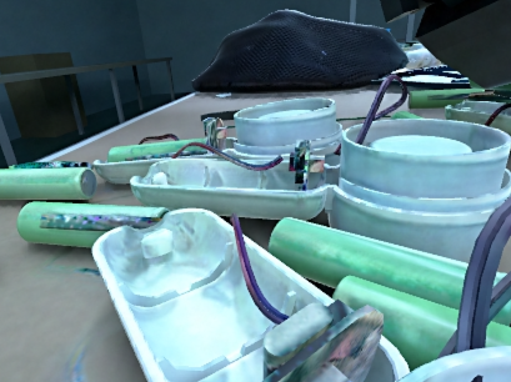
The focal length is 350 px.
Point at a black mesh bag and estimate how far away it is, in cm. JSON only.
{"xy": [329, 56], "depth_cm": 39.1}
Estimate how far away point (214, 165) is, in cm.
13.2
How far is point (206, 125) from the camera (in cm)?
14.7
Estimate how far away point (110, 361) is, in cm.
7.0
